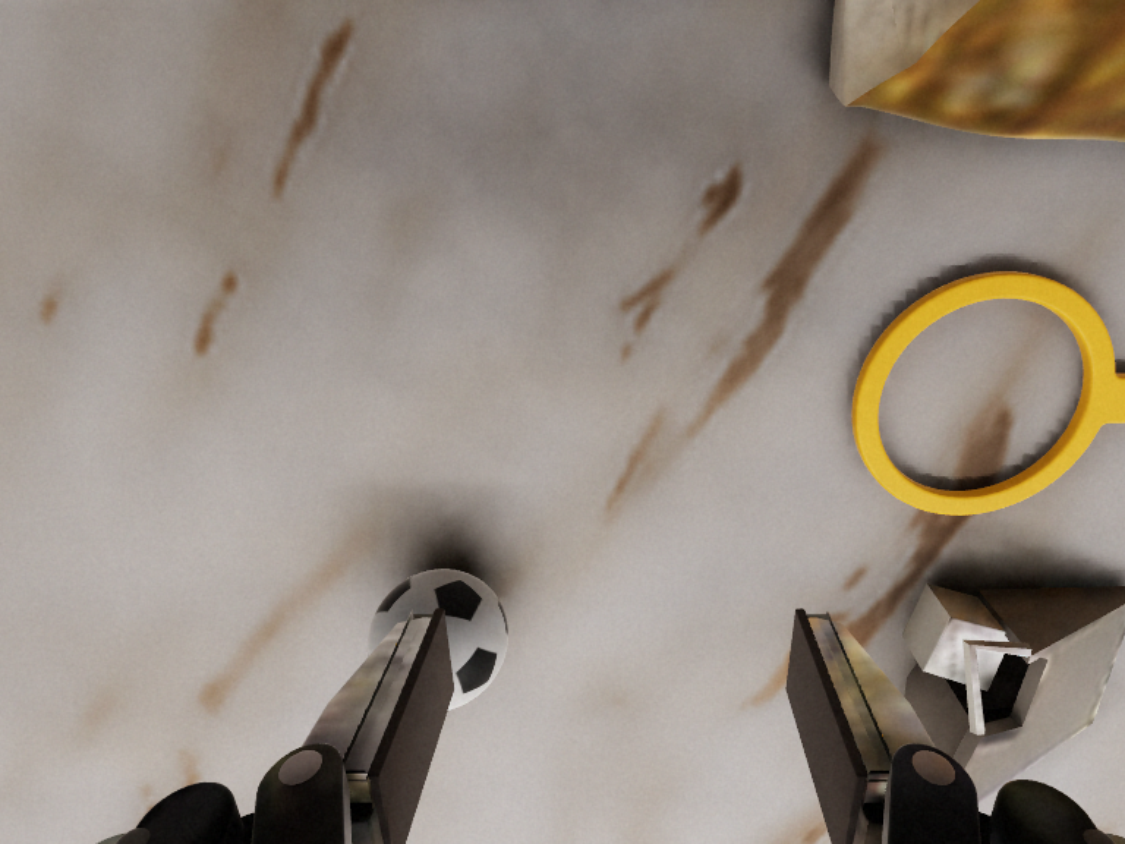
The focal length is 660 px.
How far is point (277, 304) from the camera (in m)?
0.151
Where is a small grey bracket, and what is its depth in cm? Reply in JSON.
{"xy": [1007, 740], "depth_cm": 17.0}
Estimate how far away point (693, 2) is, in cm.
12.9
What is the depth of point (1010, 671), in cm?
19.5
